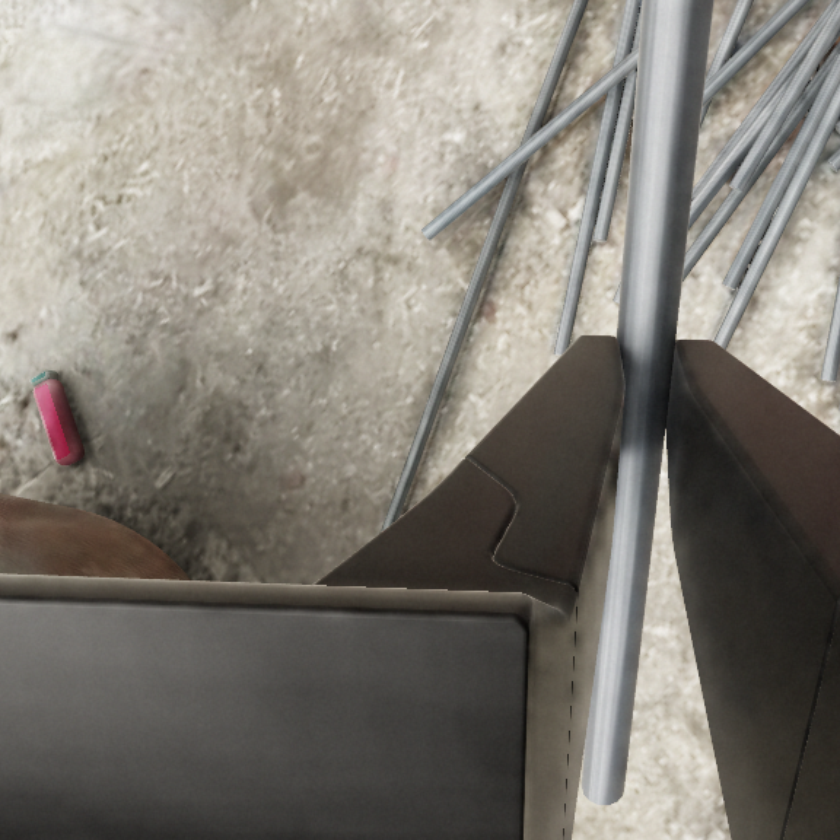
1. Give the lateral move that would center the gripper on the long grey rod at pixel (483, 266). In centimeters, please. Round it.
left: 4
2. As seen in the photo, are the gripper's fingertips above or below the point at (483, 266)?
below
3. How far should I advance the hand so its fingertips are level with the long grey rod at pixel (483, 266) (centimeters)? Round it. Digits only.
31
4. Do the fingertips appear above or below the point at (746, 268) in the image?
below
